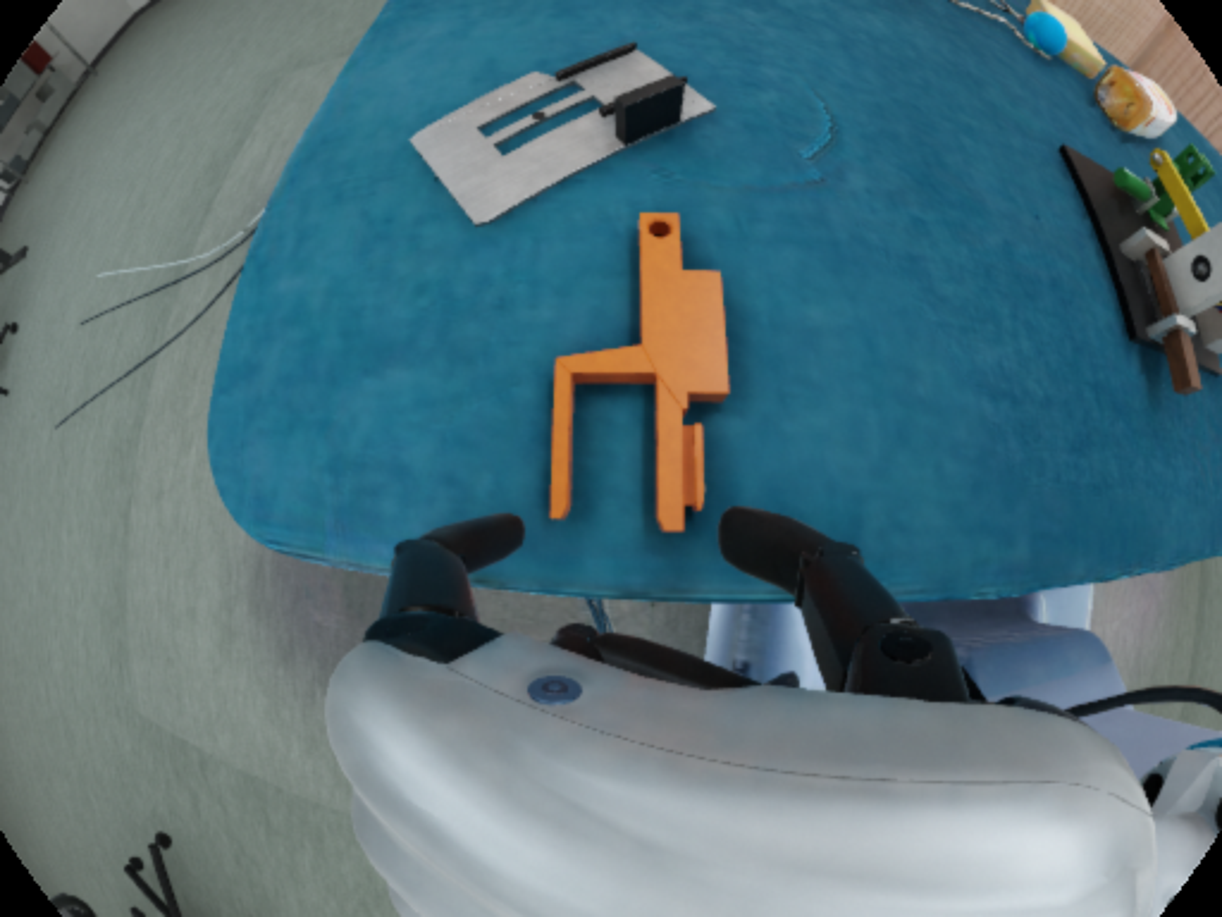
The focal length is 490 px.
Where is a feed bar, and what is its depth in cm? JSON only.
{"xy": [695, 306], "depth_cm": 17.5}
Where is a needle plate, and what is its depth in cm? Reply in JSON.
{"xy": [636, 96], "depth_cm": 17.5}
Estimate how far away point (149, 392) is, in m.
0.954
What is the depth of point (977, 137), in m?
0.207
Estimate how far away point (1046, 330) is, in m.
0.185
